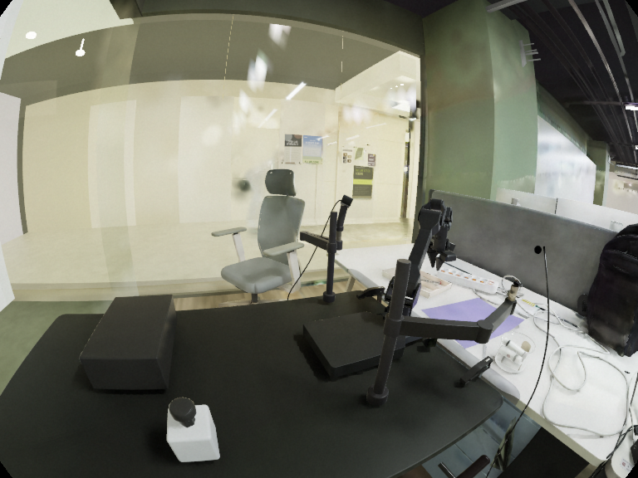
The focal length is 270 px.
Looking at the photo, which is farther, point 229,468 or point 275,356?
point 275,356

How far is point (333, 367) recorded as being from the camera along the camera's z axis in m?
0.535

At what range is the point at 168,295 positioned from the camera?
67.3 centimetres

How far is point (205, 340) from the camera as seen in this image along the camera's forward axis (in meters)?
0.657

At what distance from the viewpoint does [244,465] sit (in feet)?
1.037

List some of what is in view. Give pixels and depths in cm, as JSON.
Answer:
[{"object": "clear tub", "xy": [511, 360], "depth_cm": 53.3}, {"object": "chair", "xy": [282, 219], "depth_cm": 210.0}, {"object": "white power strip", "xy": [458, 279], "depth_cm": 111.9}]

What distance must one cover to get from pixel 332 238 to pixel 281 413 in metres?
0.549

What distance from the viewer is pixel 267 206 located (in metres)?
2.184

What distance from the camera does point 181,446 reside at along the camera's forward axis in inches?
10.84

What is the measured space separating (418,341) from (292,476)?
0.514m

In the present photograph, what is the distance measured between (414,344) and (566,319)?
76.1 centimetres

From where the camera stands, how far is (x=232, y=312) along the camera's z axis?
822mm

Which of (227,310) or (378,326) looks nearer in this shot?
(378,326)

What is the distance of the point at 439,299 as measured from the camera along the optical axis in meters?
0.988

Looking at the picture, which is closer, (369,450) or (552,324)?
(369,450)

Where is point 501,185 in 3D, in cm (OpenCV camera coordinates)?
(172.0, -50.6, 209.1)

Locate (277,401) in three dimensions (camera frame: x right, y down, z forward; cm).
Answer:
(-8.4, 33.4, 47.7)

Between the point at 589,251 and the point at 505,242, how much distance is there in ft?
1.613
